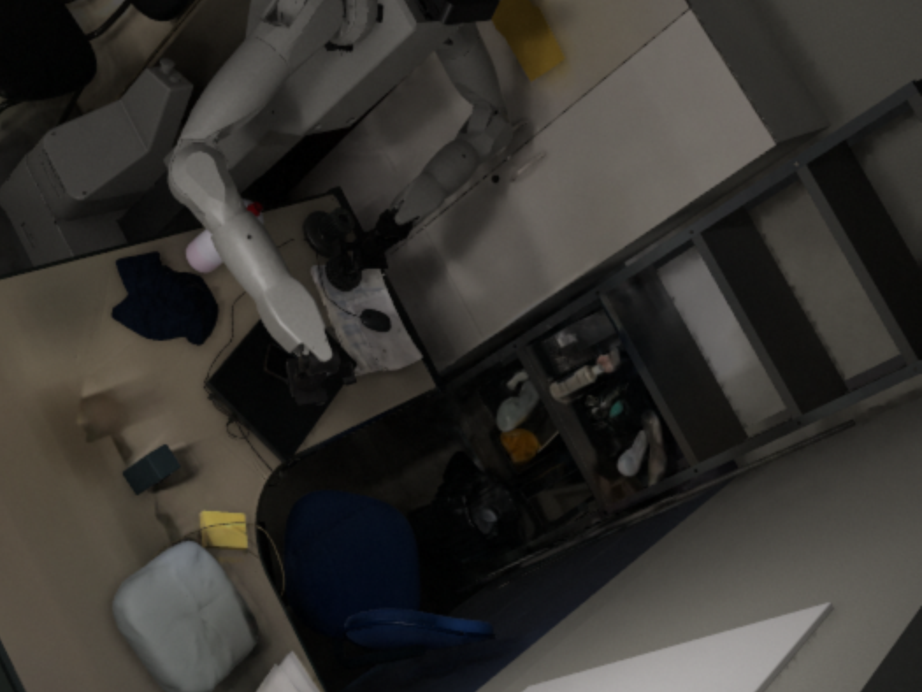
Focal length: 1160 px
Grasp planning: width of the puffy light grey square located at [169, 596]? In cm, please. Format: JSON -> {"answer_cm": 24}
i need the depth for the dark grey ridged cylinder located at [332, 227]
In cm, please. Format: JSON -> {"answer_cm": 294}
